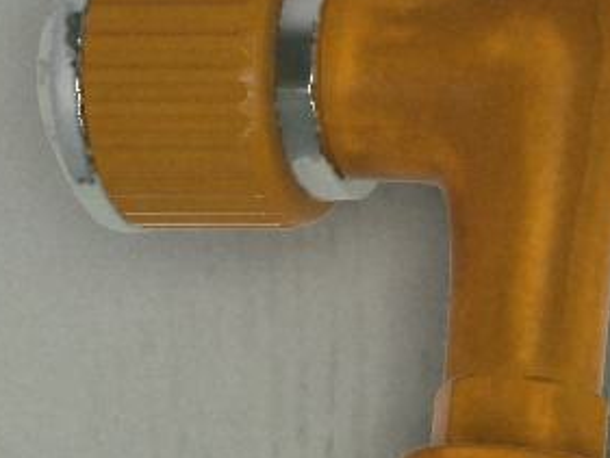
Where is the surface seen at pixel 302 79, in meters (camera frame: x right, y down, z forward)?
(0.000, -0.017, 0.339)

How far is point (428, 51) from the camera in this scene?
1.103 feet

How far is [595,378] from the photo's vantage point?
32.9cm

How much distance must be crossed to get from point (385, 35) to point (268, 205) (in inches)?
0.99

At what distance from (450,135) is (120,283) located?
0.212 feet

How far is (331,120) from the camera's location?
341mm

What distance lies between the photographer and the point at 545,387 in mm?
323

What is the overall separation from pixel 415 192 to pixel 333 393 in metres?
0.027

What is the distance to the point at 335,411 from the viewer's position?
0.361 metres

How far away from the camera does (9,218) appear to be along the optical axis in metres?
0.395

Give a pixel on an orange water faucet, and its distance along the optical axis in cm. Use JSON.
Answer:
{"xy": [315, 105], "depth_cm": 33.9}

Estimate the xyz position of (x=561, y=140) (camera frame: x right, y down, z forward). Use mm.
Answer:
(29, -10, 331)

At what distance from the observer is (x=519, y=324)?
1.069 feet

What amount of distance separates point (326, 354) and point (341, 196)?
0.080 ft

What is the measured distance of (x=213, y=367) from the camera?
37.2cm
